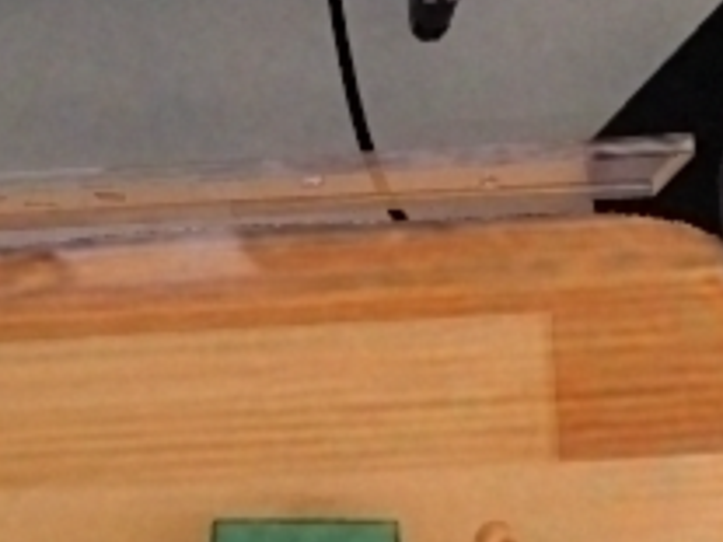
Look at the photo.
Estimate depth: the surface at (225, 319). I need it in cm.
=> 23.6 cm.
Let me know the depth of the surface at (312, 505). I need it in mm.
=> 231 mm.
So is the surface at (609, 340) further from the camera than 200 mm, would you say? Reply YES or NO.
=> YES.
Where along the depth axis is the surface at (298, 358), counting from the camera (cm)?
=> 23.5 cm.
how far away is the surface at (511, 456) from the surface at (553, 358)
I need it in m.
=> 0.021 m.
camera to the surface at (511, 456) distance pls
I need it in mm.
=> 235 mm.
